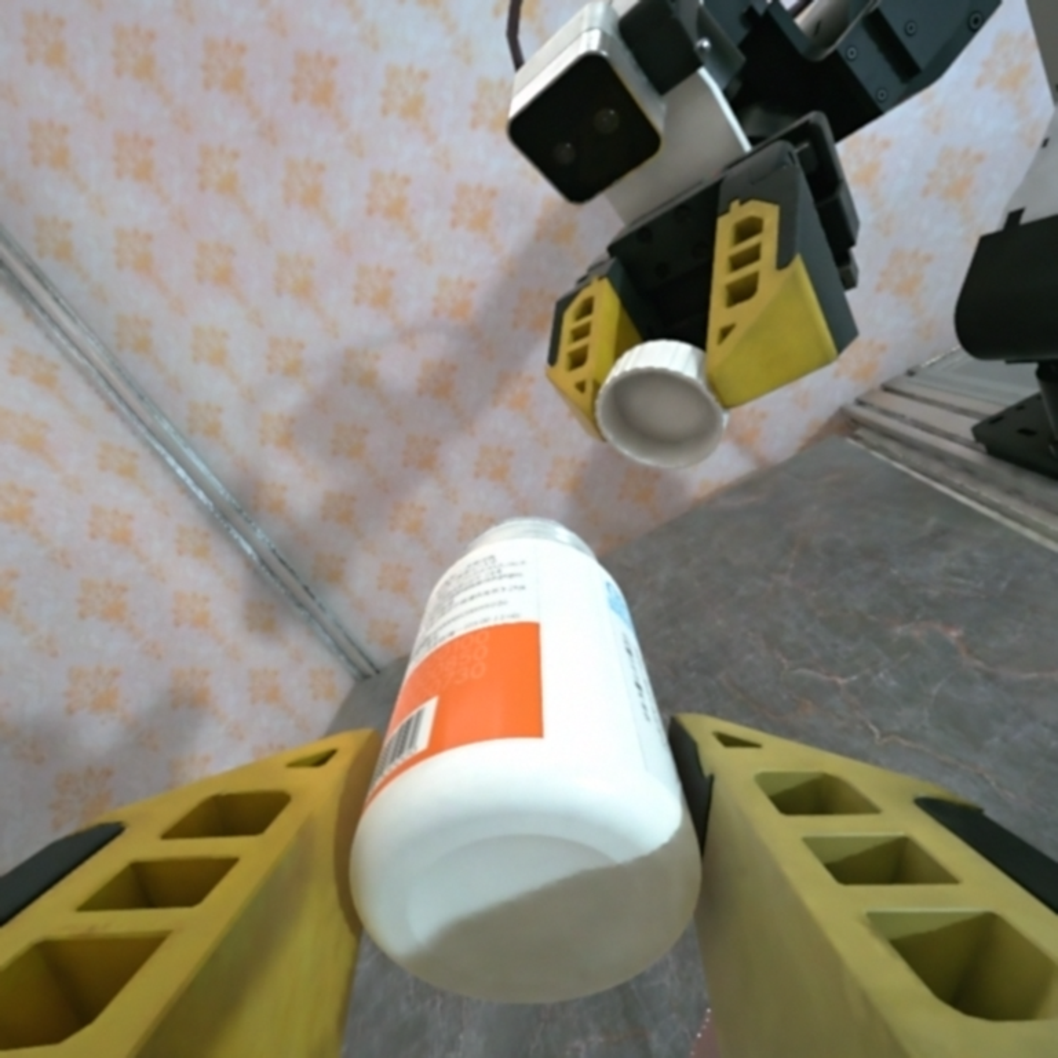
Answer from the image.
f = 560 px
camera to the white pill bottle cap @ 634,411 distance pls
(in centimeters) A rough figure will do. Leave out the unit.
20
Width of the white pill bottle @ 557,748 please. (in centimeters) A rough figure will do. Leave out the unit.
4
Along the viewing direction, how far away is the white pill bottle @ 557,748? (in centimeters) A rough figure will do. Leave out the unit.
6
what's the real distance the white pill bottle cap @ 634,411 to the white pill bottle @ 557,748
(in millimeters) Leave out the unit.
154
